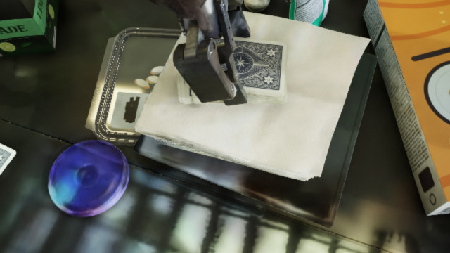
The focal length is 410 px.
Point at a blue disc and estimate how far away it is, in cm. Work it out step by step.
Position in the image: (74, 187)
Edges: (58, 207), (118, 148)
Apparent size = √((118 - 58)² + (207 - 148)²) = 84 px
Real size ≈ 9.1 cm
Distance = focal length × real size / apparent size = 410 × 9.1 / 84 = 44.4 cm
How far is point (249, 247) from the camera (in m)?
0.427
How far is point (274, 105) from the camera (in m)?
0.401
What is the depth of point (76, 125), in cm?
50.2
